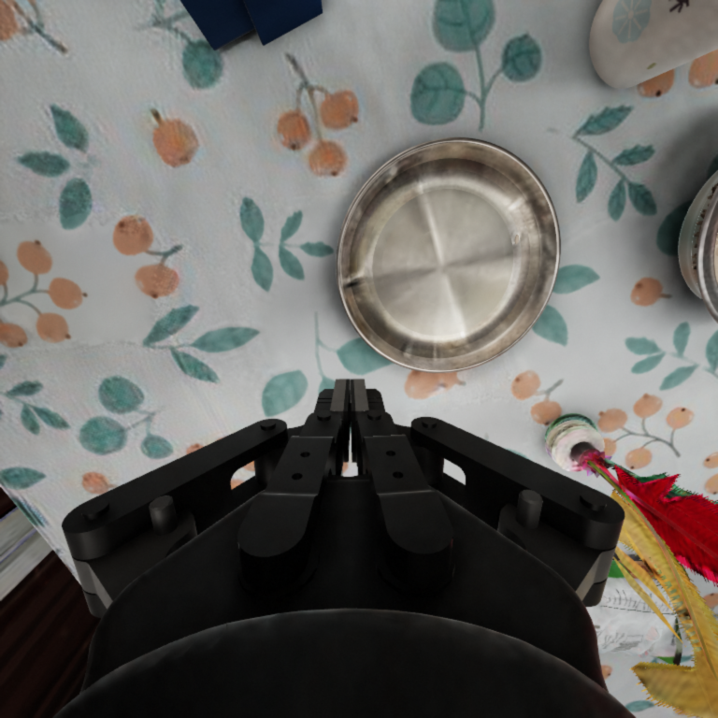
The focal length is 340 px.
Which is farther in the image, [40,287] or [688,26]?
[40,287]

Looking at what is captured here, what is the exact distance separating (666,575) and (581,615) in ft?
0.496

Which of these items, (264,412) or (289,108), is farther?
(264,412)

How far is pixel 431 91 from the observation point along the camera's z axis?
0.191 m

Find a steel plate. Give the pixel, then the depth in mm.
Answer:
[426, 221], 211 mm

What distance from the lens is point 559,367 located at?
9.60 inches

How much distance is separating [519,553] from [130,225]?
255mm

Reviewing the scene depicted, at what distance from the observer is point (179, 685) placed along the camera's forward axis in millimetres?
25

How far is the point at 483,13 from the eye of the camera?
0.595ft

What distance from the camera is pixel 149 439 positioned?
25.4cm

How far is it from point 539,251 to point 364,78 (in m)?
0.145

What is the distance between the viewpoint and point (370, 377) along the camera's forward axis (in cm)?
24.3

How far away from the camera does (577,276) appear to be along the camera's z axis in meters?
0.225

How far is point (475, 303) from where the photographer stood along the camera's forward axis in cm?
22.7

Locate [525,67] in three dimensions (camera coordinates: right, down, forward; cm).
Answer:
(9.4, -16.4, 18.9)

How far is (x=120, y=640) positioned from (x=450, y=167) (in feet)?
0.767

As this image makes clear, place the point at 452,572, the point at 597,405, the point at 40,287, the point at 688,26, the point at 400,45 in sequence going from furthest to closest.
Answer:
the point at 597,405, the point at 40,287, the point at 400,45, the point at 688,26, the point at 452,572

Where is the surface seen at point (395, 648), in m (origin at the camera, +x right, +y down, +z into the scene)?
(0.003, 0.023, 0.026)

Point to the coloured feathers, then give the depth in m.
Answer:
(672, 527), 0.171 m
